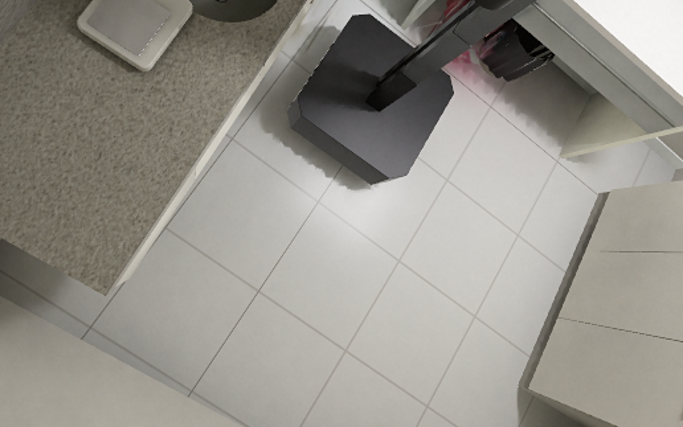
Operator: By what amount is pixel (x=624, y=122) deeper than pixel (x=5, y=267)? Roughly is fine.
Robot: 2 feet
Operator: By what amount is pixel (x=547, y=94) deeper than the white square appliance at (x=138, y=5)?
(a) 3 feet
(b) 5 feet
Robot: b
Operator: By what amount is pixel (x=413, y=107) deeper than pixel (x=77, y=132)?
(a) 2 feet
(b) 8 feet
(c) 4 feet
(d) 5 feet
Robot: c
Operator: depth of pixel (x=369, y=102)
(a) 2 feet
(b) 3 feet
(c) 13 feet
(d) 7 feet
Robot: d
